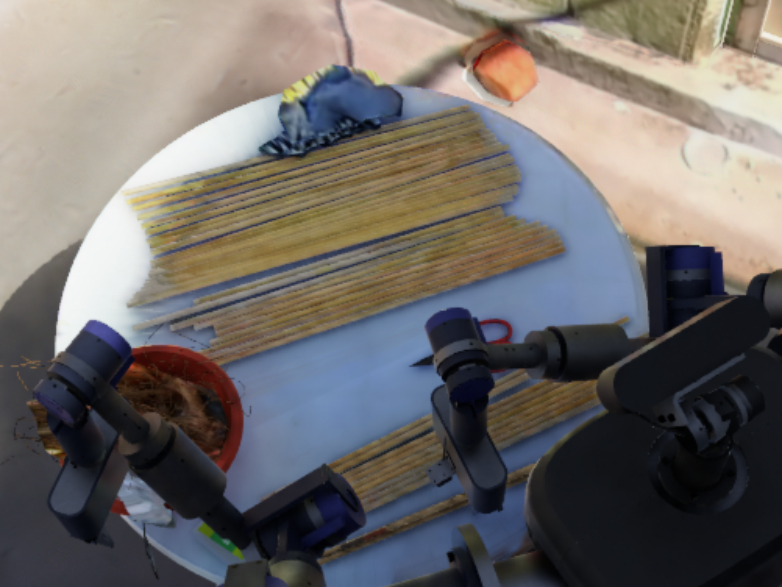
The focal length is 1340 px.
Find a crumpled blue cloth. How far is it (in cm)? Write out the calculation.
Location: (337, 94)
Opposite edges: (278, 113), (387, 84)
Apparent size = sqrt((387 - 278)^2 + (113 - 84)^2) = 113 px
Actual size ≈ 19.0 cm
Distance = focal length * actual size / apparent size = 1340 * 19.0 / 113 = 225.3 cm
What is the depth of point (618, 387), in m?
1.099
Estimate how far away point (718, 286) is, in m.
1.723
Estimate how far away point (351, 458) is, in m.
1.908
